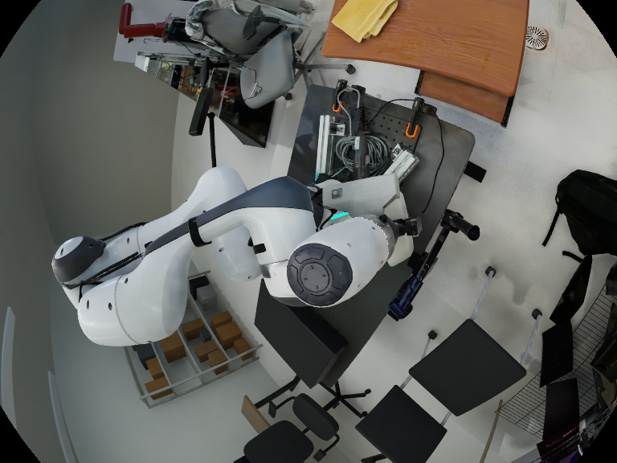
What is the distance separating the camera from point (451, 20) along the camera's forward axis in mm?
359

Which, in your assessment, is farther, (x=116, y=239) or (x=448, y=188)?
(x=448, y=188)

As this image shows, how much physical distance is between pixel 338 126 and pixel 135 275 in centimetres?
67.7

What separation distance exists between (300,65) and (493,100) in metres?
1.229

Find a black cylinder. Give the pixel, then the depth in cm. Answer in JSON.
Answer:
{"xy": [359, 152], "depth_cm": 64.5}

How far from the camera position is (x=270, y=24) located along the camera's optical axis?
2.998 feet

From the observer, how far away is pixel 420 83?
3.405 ft

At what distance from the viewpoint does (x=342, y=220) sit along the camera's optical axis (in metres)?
0.688

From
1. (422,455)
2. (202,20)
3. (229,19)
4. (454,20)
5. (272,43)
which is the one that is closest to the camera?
(454,20)

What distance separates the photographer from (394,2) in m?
0.423

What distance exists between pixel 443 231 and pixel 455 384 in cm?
87.0

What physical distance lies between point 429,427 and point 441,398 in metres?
0.155

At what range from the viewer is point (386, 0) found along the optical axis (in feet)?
1.404

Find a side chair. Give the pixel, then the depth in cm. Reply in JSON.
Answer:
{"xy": [459, 379], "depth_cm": 78.3}

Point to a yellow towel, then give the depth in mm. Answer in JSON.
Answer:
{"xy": [369, 21], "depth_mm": 489}

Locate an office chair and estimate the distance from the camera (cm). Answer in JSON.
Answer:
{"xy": [267, 70], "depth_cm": 117.7}

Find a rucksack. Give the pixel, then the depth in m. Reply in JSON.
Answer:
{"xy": [574, 192], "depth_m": 0.575}

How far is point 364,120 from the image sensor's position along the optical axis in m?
0.638

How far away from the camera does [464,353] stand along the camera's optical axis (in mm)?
766

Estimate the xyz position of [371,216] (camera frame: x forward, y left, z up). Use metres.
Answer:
(0.359, -0.095, 0.022)

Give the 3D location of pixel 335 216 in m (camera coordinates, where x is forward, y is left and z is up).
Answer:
(0.632, -0.070, 0.039)

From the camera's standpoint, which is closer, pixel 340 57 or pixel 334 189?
pixel 334 189
